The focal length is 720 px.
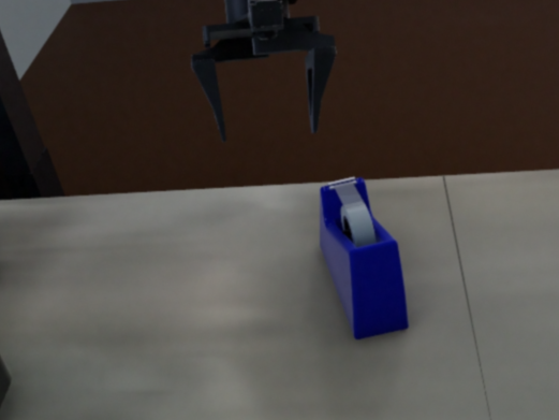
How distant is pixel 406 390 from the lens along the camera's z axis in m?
0.62

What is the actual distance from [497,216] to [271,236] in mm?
245

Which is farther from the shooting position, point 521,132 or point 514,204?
point 521,132

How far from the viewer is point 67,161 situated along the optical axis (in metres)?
2.33

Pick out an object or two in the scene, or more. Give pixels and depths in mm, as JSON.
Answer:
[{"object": "blue tape dispenser", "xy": [350, 271], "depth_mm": 637}]

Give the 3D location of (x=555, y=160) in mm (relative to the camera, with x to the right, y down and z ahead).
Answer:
(780, -140, 2048)

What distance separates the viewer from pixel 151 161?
227.4 cm

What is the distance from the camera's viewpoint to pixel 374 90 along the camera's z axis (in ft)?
8.06

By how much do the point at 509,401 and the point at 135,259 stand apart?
41.1cm

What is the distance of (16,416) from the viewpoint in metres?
0.65

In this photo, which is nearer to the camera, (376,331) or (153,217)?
(376,331)

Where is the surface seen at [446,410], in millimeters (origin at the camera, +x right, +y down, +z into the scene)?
(139, 167, 601)

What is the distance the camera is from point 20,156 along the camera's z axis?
1.20 m

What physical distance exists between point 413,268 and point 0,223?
1.622ft

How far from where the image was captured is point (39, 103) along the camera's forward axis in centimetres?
265.4

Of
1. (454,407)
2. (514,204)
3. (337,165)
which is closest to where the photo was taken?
(454,407)

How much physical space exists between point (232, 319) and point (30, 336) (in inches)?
8.02

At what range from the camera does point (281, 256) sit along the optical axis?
77.1 centimetres
